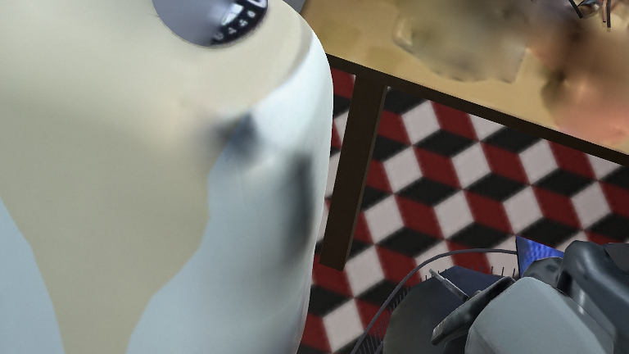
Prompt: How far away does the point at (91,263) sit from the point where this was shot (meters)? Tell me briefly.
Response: Depth: 1.67 m.

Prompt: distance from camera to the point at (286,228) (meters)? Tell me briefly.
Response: Maybe 1.59 m.

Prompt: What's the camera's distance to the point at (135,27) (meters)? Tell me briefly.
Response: The depth is 1.50 m.

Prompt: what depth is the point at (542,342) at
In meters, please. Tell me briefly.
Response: 1.67 m or so.

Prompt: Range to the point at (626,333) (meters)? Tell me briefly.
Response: Roughly 1.71 m from the viewpoint.

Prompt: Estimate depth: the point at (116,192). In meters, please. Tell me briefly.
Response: 1.53 m from the camera.

